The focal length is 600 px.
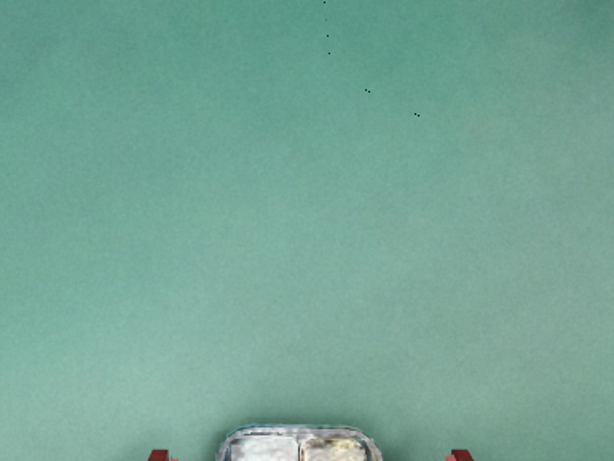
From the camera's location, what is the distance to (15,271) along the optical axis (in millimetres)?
178

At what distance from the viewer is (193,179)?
18.6cm

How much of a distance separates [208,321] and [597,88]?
146mm

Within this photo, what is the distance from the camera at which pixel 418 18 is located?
0.201 meters

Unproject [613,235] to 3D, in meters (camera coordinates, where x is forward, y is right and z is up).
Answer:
(0.188, 0.094, -0.001)

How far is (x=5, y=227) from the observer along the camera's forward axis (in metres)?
0.180

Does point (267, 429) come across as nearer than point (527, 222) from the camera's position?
Yes

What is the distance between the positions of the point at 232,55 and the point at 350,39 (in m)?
0.040

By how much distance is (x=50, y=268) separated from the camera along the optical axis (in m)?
0.178

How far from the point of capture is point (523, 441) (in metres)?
0.175

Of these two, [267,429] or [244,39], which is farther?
[244,39]

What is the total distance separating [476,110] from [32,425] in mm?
164

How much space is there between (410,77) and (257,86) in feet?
0.165

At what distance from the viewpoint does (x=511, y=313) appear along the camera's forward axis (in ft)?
0.597

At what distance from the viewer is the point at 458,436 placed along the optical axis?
174 millimetres

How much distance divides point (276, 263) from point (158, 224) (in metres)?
0.038

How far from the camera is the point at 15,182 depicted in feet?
0.600

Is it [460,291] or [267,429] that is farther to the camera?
[460,291]

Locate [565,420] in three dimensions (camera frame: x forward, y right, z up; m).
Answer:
(0.177, 0.074, -0.054)

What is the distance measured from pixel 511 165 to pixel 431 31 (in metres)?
0.052

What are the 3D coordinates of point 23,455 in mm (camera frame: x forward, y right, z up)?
(168, -80, -63)
